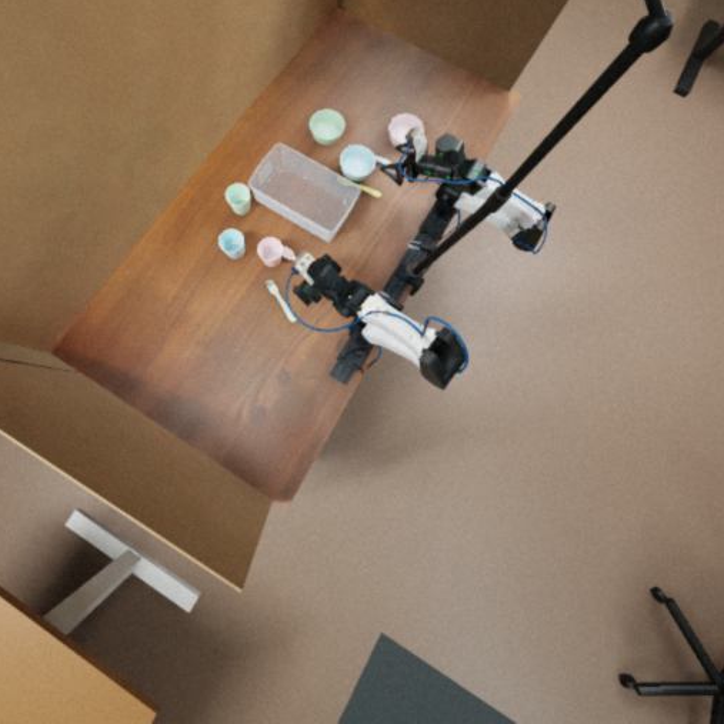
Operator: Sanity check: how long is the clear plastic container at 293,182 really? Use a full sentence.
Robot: The length of the clear plastic container at 293,182 is about 1.1 feet.
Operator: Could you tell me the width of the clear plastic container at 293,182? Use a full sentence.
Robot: The breadth of the clear plastic container at 293,182 is about 0.6 feet.
